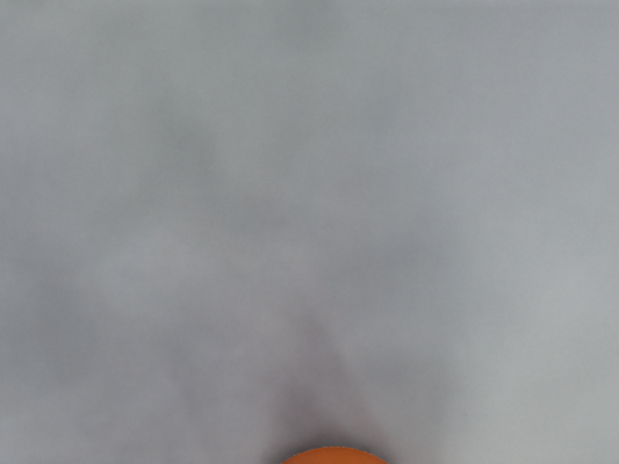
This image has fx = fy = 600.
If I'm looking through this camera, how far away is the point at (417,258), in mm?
Around 210 mm.
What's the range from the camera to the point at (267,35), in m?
Around 0.210 m.
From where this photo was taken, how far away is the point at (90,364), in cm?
21.2 cm.
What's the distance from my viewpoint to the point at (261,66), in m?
Roughly 0.210 m from the viewpoint.
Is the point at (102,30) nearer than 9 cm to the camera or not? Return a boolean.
false
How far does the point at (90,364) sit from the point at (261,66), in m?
Estimated: 0.120 m.
